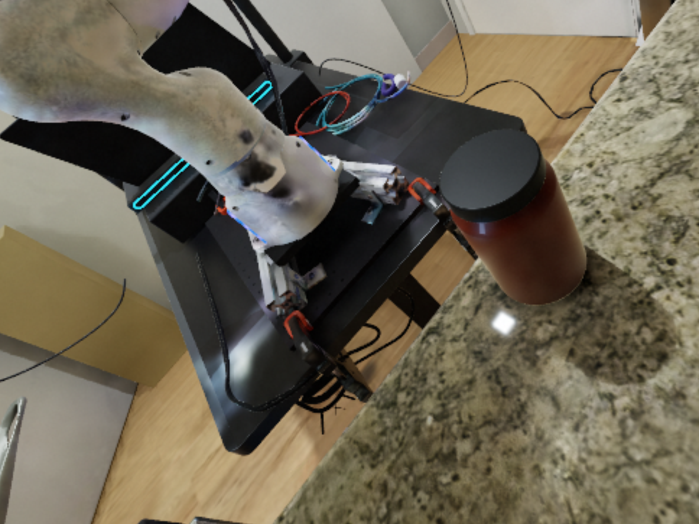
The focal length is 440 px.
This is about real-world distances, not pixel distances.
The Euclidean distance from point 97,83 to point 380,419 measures 403 mm.
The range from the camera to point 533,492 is 265 mm.
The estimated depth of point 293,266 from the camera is 679 mm.
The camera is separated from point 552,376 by 290 mm.
